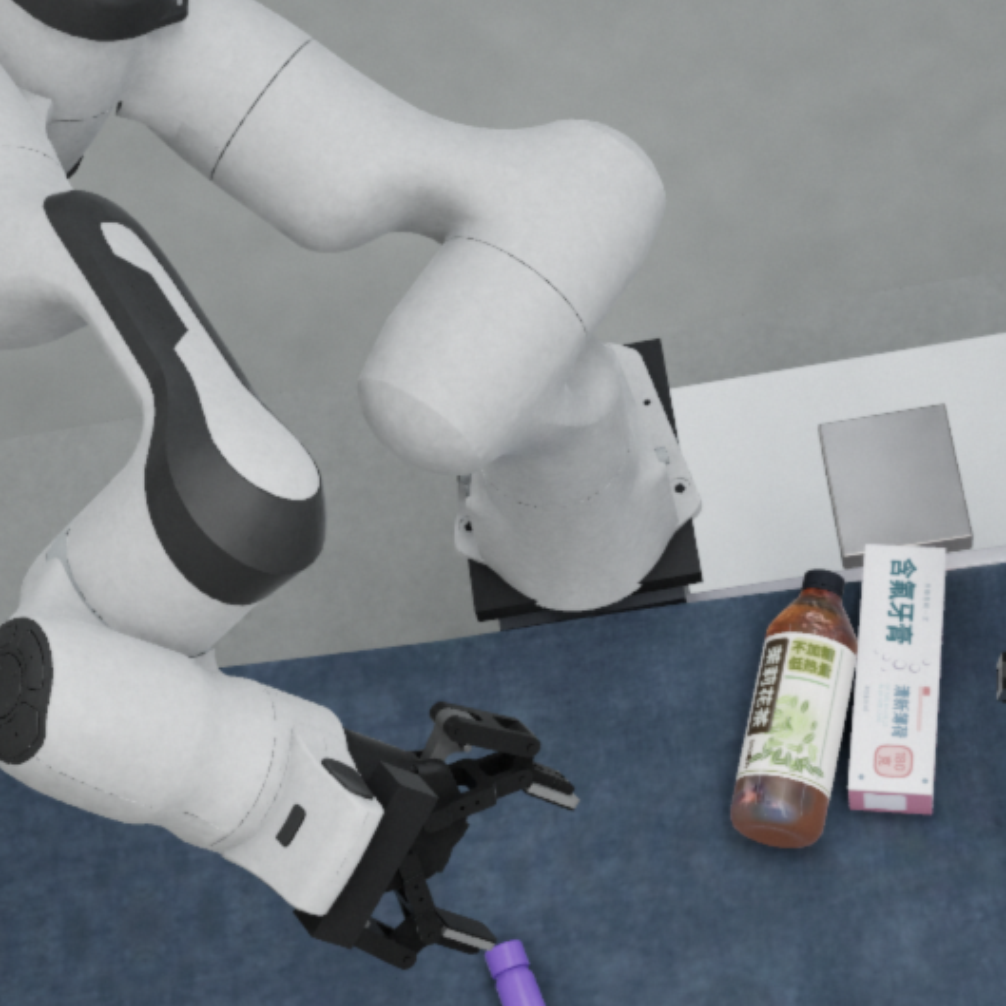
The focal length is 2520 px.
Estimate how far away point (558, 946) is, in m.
1.76
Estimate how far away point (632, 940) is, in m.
1.76
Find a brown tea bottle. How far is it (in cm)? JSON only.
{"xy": [801, 717], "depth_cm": 174.1}
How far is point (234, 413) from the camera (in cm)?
124.4
